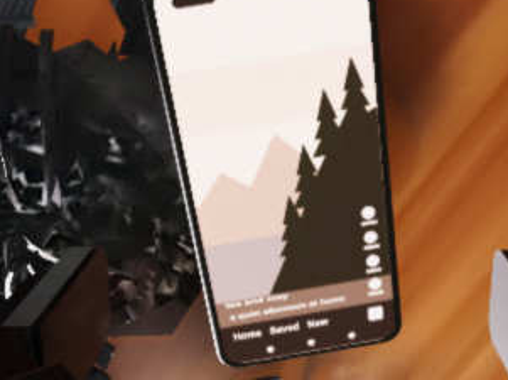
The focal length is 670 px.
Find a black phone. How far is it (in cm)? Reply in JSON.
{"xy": [254, 166], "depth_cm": 24.8}
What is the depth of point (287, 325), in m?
0.276
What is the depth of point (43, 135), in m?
0.247
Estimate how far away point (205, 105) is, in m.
0.238
